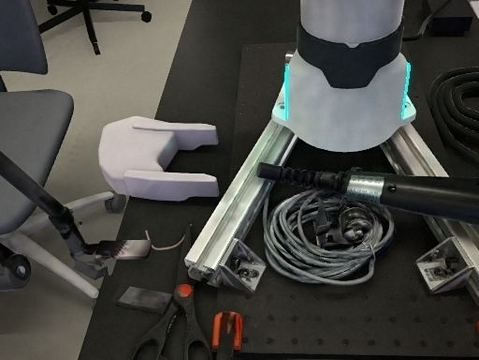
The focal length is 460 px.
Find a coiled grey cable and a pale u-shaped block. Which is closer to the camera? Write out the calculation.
Coiled grey cable: pixel (290, 204), depth: about 56.5 cm
Pale u-shaped block: pixel (152, 146), depth: about 66.4 cm
Depths: 56.5 < 66.4
Closer to the camera: coiled grey cable
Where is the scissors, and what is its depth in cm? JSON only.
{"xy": [188, 294], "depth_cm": 51.8}
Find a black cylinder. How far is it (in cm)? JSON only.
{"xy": [454, 198], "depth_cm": 48.1}
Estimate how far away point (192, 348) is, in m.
0.488
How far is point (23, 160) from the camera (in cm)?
105.9
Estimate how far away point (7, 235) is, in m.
1.306
